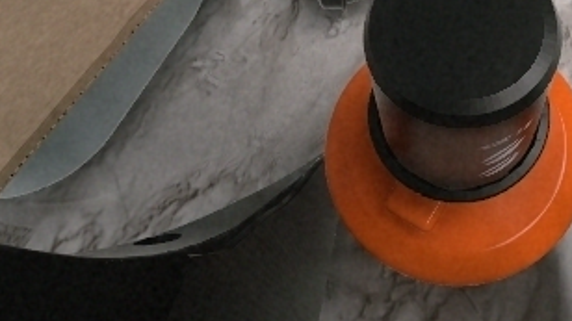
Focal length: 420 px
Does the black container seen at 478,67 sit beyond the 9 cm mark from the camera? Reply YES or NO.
NO
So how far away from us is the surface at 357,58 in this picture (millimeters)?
182 mm
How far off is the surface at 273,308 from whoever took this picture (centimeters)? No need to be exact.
11 cm
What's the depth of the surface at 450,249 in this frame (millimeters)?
86 mm
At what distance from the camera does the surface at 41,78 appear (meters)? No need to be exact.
0.13 m
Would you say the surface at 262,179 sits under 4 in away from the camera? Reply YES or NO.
NO
